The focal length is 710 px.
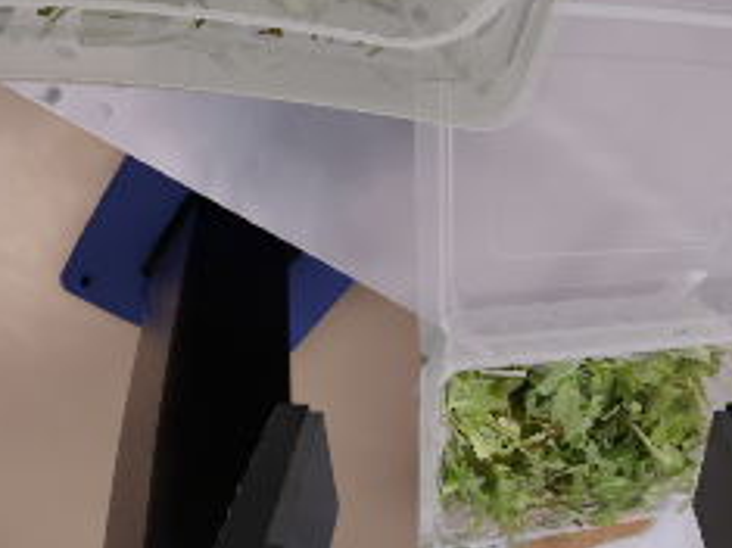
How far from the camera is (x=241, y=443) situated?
71.8cm

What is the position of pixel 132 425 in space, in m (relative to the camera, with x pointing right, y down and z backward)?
(-0.272, 0.166, -0.773)

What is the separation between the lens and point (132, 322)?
1168mm

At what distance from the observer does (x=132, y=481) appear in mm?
680

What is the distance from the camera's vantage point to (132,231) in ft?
3.493

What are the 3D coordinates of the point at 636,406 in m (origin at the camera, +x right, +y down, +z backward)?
(0.097, 0.047, -0.238)

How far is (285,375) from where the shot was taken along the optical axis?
33.41 inches

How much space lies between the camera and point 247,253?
0.988 metres

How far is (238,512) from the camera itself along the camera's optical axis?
112 mm

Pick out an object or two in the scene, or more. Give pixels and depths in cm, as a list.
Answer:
- greens (562, 425): 23.1 cm

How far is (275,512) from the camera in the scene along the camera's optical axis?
4.41 inches
